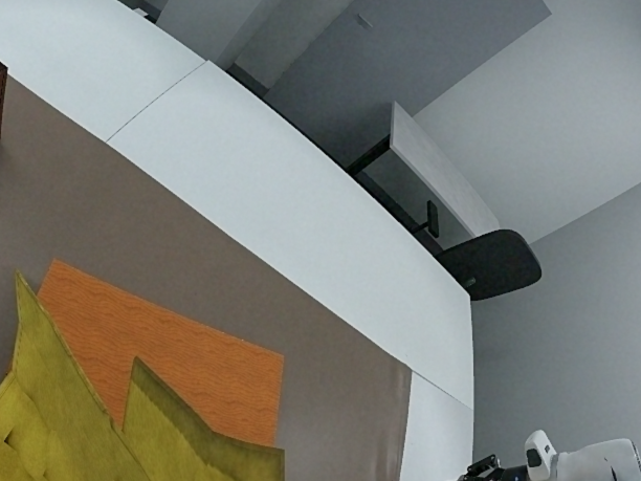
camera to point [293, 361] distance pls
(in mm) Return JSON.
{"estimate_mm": 859}
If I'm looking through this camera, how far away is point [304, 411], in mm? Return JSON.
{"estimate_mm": 807}
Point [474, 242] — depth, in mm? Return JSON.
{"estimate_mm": 1751}
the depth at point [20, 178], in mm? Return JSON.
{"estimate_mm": 584}
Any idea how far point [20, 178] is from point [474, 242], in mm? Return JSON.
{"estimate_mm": 1811}
